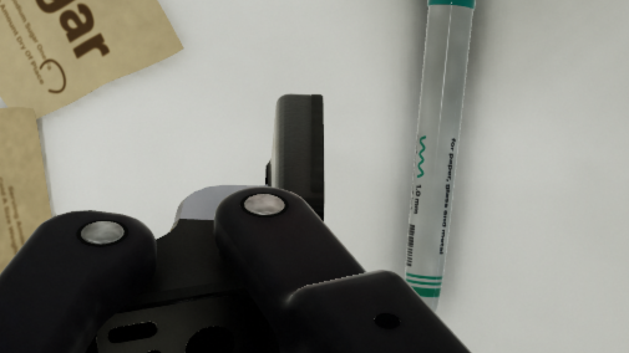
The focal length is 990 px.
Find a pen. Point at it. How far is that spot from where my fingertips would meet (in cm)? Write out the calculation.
Where the fingertips would meet: pixel (490, 141), depth ≈ 16.8 cm
Pen: pixel (439, 122), depth ≈ 25.8 cm
Ahead = object depth − fingertip depth = 25.8 − 16.8 = 9.0 cm
Right of the fingertips ≈ 0.2 cm
Down from the fingertips ≈ -0.9 cm
Distance = √(ahead² + right² + down²) = √(9.0² + 0.2² + (-0.9)²) = 9.0 cm
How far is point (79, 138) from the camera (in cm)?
26.4
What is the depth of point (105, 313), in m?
0.10
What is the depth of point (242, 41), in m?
0.27
